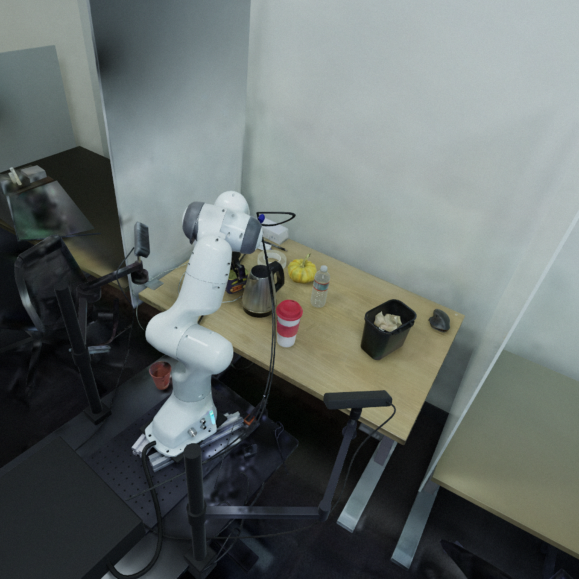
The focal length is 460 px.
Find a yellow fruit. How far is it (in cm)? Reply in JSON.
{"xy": [295, 270], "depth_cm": 199.2}
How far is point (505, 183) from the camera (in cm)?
172.7
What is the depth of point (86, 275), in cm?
306.2
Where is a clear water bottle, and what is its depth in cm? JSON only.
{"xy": [318, 297], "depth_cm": 187.8}
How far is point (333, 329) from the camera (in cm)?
183.6
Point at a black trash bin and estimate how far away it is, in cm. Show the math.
Pixel: (378, 344)
Edge pixels: (370, 356), (399, 300)
Apparent size = √((399 - 370)² + (356 - 300)²) = 63 px
Actual size ≈ 24.2 cm
Depth = focal length × actual size / apparent size = 460 × 24.2 / 63 = 176.7 cm
